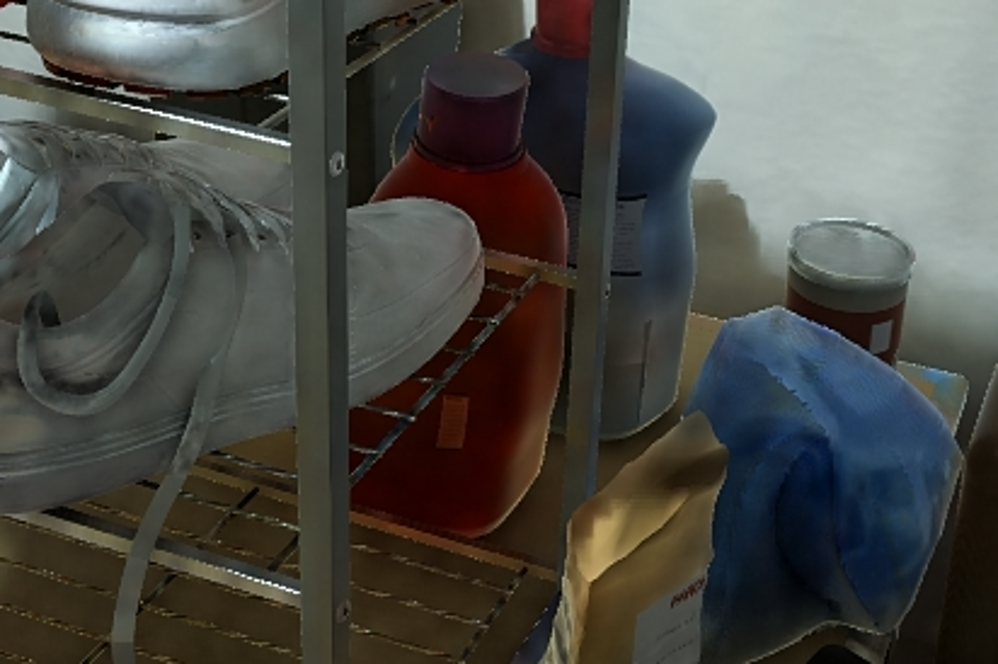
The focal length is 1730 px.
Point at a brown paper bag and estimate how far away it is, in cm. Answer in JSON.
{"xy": [638, 573], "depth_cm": 78.4}
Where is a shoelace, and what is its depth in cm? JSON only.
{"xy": [144, 534], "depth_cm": 69.8}
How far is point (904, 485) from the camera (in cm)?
101.5
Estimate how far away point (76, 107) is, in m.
0.621
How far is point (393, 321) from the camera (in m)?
0.804
